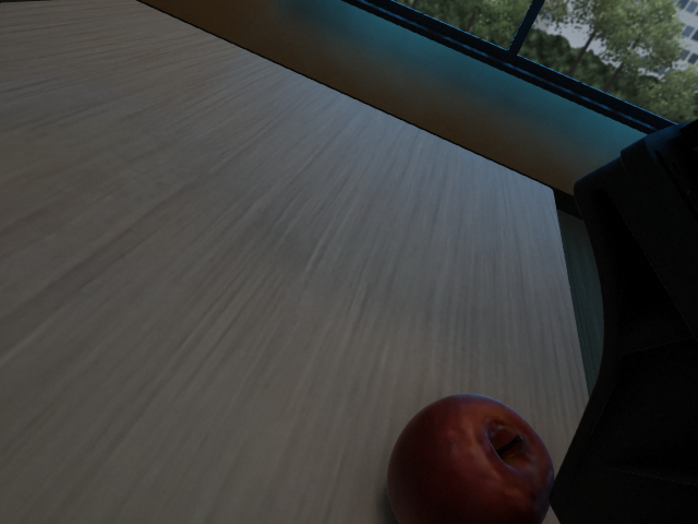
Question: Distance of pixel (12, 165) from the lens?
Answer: about 0.361m

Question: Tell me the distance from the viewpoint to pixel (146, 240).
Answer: about 0.345m

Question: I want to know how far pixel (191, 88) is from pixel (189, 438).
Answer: about 0.468m

